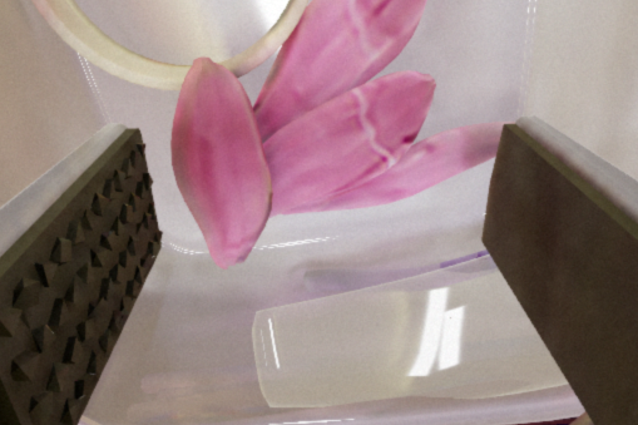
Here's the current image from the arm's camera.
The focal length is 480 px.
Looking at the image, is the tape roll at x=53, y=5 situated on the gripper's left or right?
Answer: left
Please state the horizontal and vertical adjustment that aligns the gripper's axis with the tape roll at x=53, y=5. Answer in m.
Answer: 0.049 left, 0.030 up
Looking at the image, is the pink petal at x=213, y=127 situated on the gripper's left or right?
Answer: left
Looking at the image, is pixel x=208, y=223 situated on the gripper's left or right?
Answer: left
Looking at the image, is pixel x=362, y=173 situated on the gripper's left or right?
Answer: right
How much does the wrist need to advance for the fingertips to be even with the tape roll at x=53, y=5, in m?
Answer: 0.014
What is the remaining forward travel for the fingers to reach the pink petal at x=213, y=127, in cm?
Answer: 0.8
